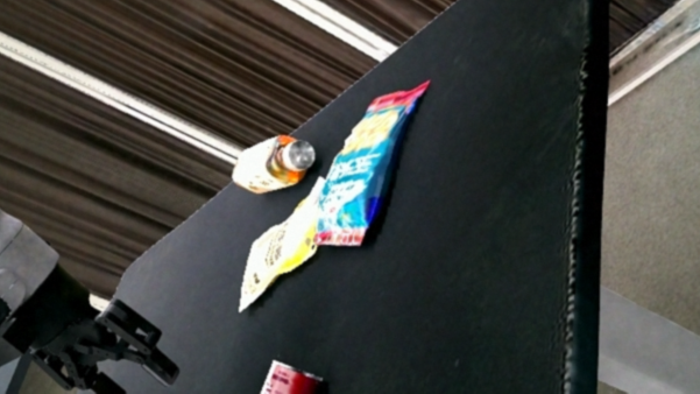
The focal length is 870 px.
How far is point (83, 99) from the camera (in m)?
2.01
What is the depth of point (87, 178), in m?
2.04
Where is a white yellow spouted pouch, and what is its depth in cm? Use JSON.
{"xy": [263, 262], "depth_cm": 111.3}
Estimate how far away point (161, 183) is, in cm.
211.2
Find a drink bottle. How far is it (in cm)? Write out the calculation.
Location: (271, 169)
Endpoints: (260, 143), (274, 189)
Span in the image = √((274 - 260)² + (189 - 143)²) = 48 px
True span ≈ 6.9 cm
Distance = focal length × true span / span in the image = 870 × 6.9 / 48 = 125.1 cm
